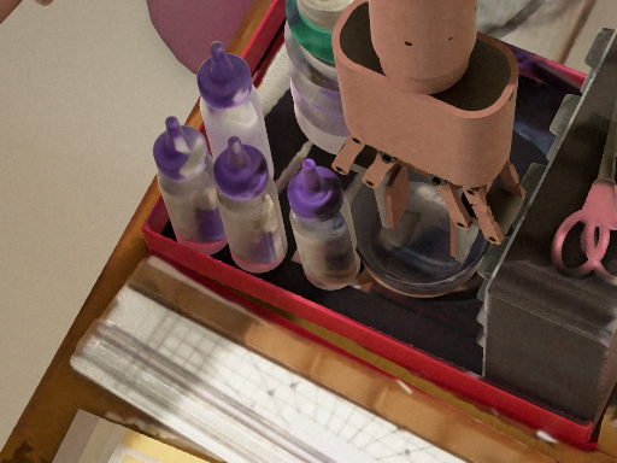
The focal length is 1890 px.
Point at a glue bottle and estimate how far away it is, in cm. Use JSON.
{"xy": [244, 227], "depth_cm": 117.7}
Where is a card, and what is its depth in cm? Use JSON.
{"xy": [88, 437], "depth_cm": 120.3}
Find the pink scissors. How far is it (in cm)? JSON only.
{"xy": [594, 210], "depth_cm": 106.3}
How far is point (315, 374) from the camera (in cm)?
120.4
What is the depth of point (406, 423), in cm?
118.6
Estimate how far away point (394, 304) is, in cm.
122.9
